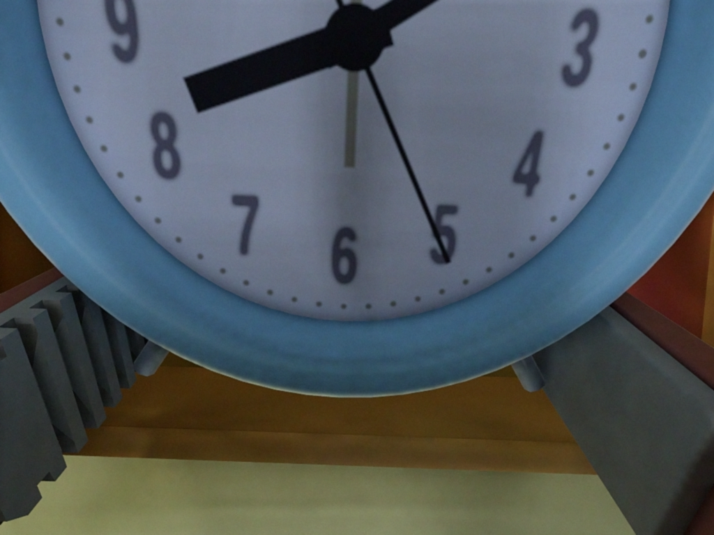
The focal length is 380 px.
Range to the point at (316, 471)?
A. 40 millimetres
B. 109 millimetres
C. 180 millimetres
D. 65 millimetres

B

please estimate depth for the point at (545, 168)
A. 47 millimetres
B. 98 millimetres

A

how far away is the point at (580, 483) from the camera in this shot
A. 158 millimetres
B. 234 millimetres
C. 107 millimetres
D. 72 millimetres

C

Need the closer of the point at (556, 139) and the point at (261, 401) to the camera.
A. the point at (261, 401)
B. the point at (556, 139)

B

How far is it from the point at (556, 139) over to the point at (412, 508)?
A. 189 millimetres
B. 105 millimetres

B

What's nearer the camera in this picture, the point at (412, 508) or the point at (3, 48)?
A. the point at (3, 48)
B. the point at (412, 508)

A

